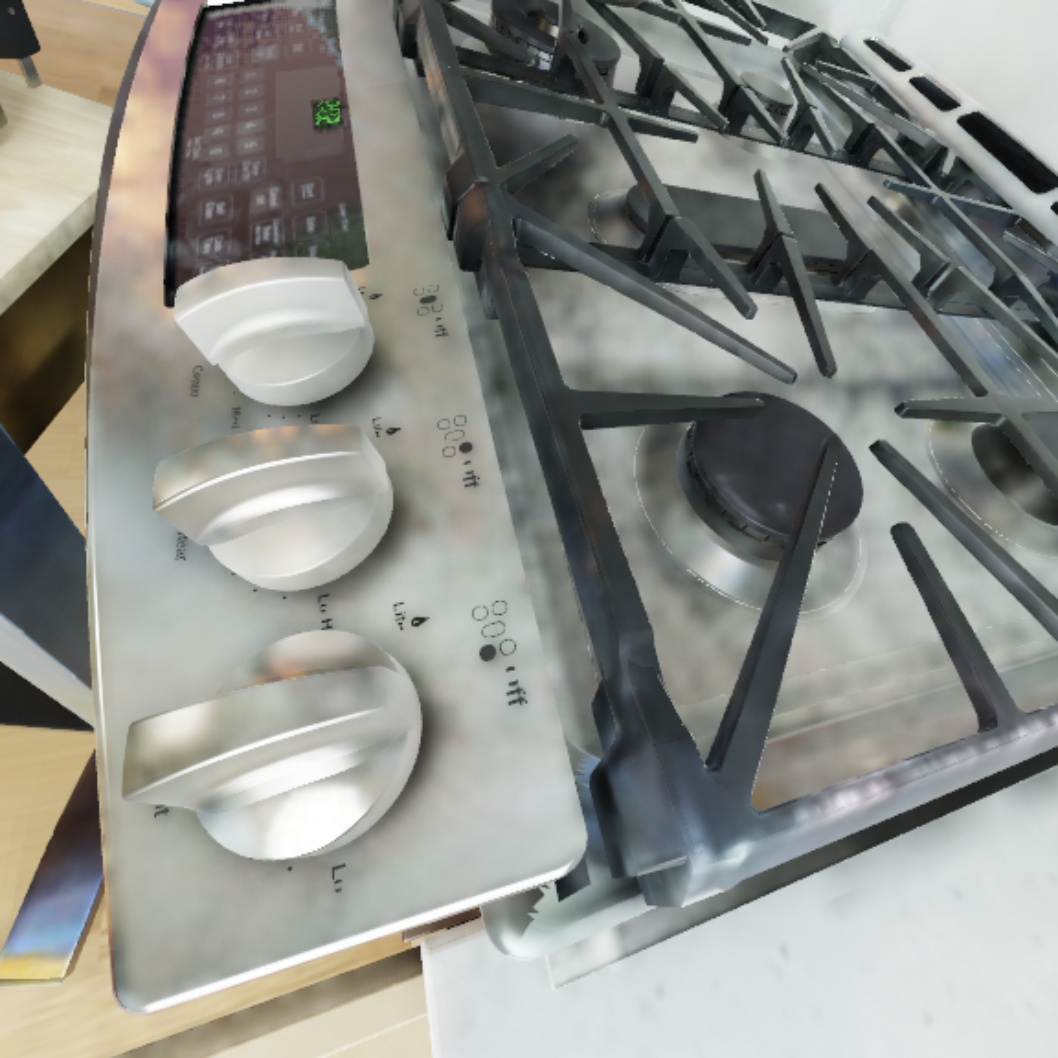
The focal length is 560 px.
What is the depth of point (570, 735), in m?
0.20
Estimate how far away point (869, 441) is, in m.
0.37
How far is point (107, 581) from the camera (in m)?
0.17
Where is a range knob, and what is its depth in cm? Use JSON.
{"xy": [302, 309], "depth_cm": 18.2}
